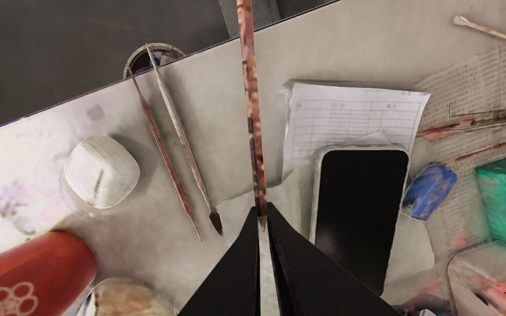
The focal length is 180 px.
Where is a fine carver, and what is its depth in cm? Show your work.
Location: (174, 174)
Edges: (127, 65), (202, 242)
Size in the image = √((202 - 127)² + (242 - 65)²) = 192 px
True size ≈ 15.9 cm
Depth = focal length × true size / size in the image = 180 × 15.9 / 192 = 14.9 cm
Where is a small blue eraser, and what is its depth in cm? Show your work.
Location: (441, 182)
Edges: (408, 216), (447, 167)
Size in the image = √((447 - 408)² + (216 - 167)²) = 63 px
True size ≈ 4.9 cm
Depth = focal length × true size / size in the image = 180 × 4.9 / 63 = 14.0 cm
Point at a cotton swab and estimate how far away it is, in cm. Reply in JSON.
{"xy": [462, 20], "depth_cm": 13.6}
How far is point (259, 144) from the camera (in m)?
0.10
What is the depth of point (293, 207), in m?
0.15
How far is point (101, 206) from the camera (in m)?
0.14
